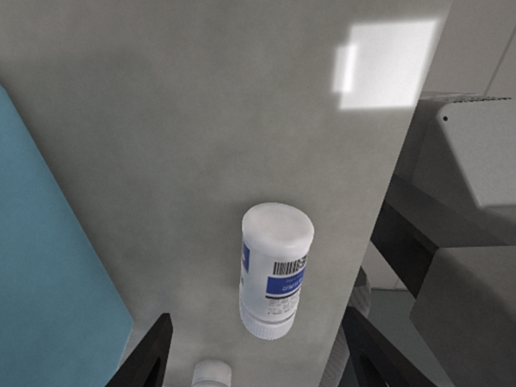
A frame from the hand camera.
What is the separation between the fingertips and the white pill bottle at (270,262)? Around 2.7 centimetres
Could you estimate how far point (70,211) is from the fingertips of the gripper? Around 15.0 centimetres
Please estimate how far point (278,310) lies ahead of the gripper tips along its pointing axis. Around 2.3 centimetres
Does the direction the gripper faces take it within 2 centimetres of point (278,310)? Return a boolean. False
Tell me the along-axis distance from the gripper's tips to point (274,323). Around 2.3 centimetres
Is point (274,323) found on the right side of the jaws from the camera's view? Return a boolean. True
